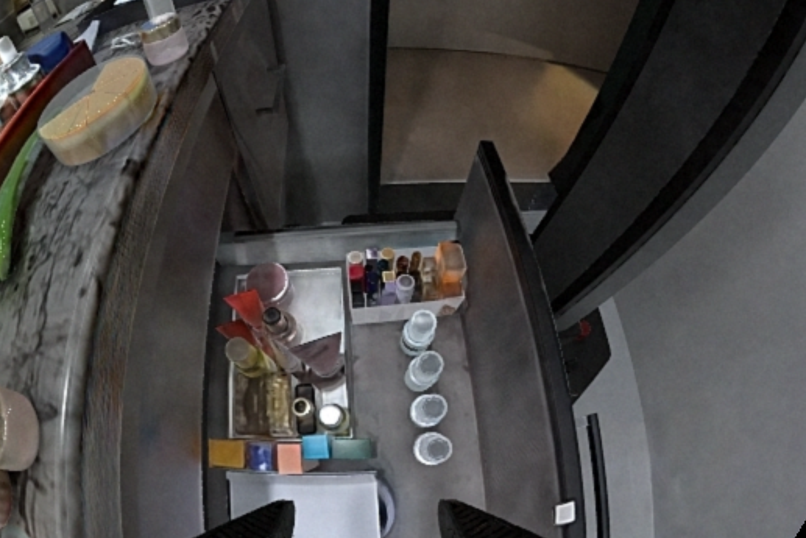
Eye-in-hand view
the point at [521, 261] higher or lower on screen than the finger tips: higher
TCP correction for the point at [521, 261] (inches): 6 right / 3 up
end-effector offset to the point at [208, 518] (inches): 9 left / 12 down / 10 forward
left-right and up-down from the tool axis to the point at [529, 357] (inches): 6 right / 1 down
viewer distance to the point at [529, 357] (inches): 12
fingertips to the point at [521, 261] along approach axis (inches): 9
